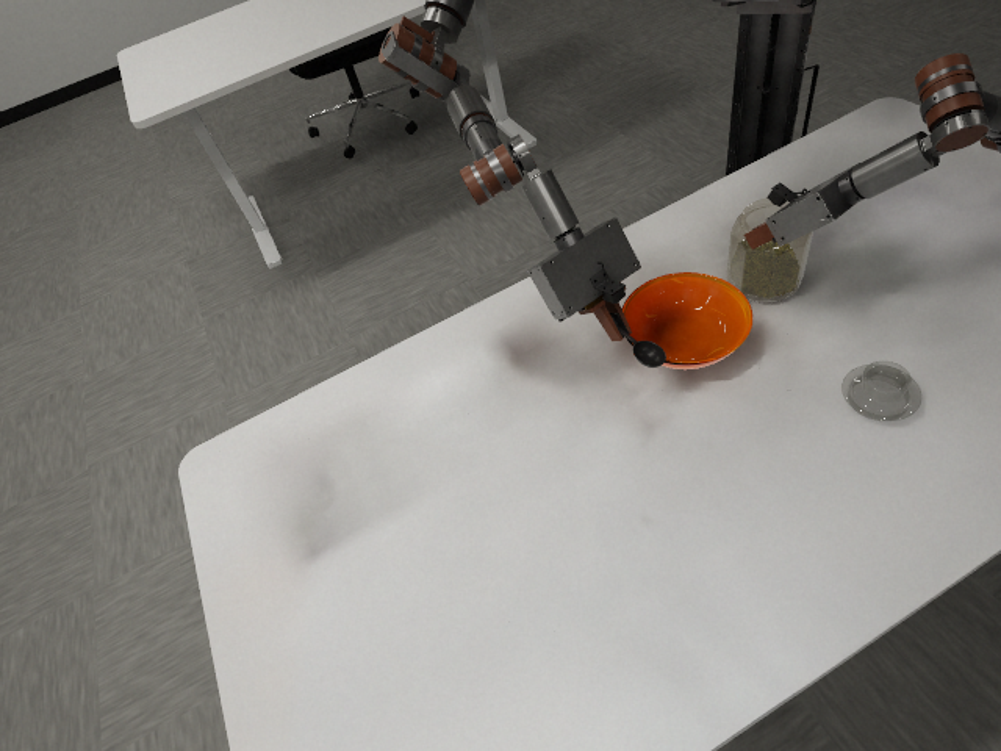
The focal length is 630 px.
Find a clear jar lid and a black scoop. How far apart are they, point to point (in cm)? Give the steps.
Clear jar lid: pixel (886, 393), depth: about 86.3 cm
Black scoop: pixel (646, 351), depth: about 92.8 cm
Offset across the image: about 31.6 cm
Depth offset = 92.8 - 86.3 = 6.5 cm
Distance = sqrt(offset across the image^2 + depth offset^2) = sqrt(31.6^2 + 6.5^2) = 32.3 cm
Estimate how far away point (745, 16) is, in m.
1.31
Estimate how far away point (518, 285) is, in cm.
122.3
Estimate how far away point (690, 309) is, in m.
1.07
